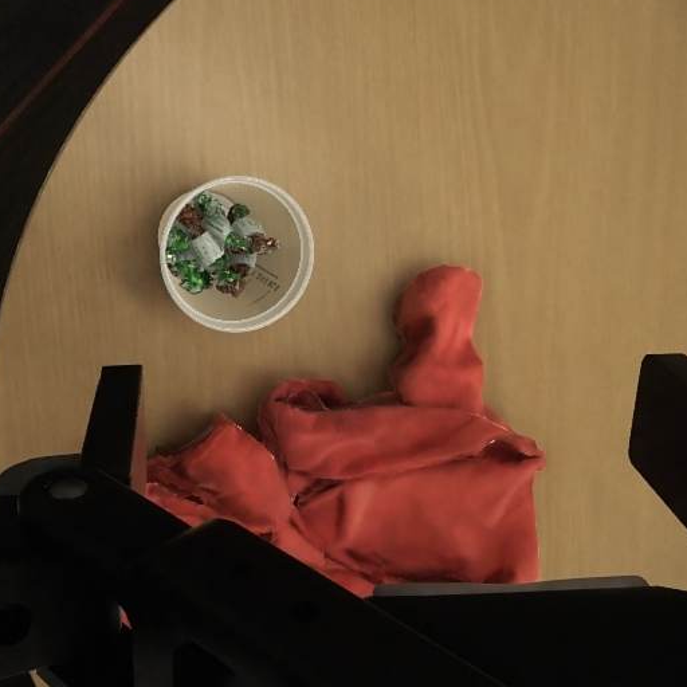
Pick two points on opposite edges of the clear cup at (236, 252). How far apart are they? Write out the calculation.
Physical size ≈ 9.2 cm
Edges: (167, 288), (306, 218)
Apparent size = √((306 − 167)² + (288 − 218)²) = 156 px
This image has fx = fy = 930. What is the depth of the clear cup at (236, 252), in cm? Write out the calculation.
Distance = focal length × physical size / apparent size = 930 × 9.2 / 156 = 54.8 cm
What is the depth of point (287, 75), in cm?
65.1
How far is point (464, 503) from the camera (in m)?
0.64
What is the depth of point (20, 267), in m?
0.63
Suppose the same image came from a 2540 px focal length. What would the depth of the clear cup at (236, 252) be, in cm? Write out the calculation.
Distance = focal length × physical size / apparent size = 2540 × 9.2 / 156 = 149.8 cm
